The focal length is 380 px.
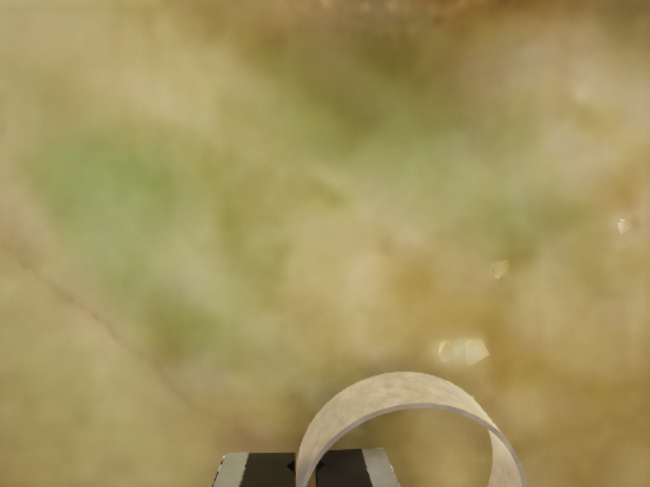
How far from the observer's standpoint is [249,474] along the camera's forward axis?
0.070 meters

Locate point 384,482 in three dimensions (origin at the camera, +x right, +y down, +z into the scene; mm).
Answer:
(10, 43, 67)

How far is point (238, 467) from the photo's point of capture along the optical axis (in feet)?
0.238

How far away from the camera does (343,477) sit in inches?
2.73

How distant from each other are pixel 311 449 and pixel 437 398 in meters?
0.027

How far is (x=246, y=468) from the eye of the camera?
0.236 ft

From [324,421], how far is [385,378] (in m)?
0.015

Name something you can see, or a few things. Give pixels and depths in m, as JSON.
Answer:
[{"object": "small ring", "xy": [366, 398], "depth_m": 0.076}]

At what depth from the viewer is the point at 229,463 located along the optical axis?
0.242ft

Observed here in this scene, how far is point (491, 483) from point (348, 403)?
1.64 inches

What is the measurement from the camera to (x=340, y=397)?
8.1 cm

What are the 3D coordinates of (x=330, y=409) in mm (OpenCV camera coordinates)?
(1, 35, 80)

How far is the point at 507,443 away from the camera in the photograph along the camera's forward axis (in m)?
0.073

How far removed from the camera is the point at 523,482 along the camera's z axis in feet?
0.246
